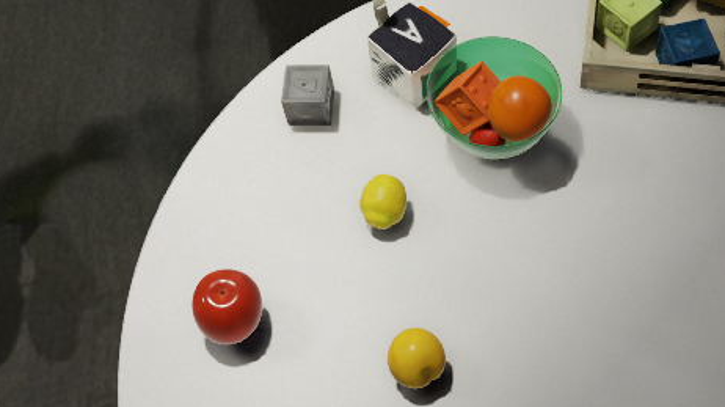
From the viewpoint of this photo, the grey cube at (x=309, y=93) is 1.31 metres away.
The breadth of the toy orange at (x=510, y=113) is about 0.07 metres.
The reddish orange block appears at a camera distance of 1.25 metres.
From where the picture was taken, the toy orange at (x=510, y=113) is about 1.19 metres away.
